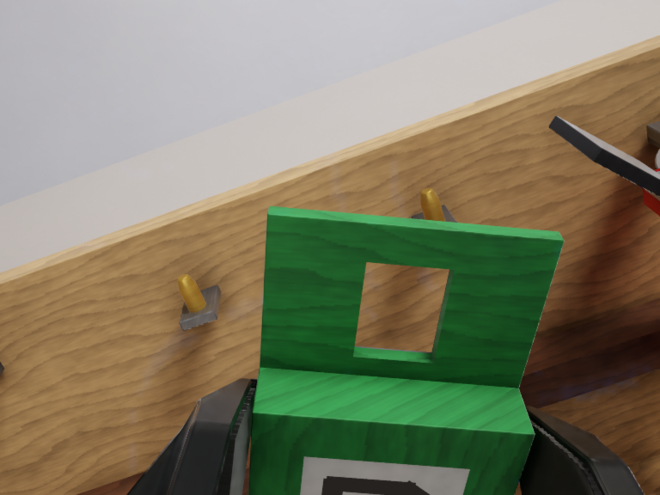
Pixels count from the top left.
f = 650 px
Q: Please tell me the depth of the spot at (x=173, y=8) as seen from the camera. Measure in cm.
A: 128.8 centimetres
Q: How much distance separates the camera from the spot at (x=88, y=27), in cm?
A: 128.4 centimetres
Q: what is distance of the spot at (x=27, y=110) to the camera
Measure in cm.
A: 133.3 centimetres
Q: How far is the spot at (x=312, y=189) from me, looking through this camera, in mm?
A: 176 millimetres
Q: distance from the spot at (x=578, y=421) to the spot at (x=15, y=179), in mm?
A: 1405 millimetres
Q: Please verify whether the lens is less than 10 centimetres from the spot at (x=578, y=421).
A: no
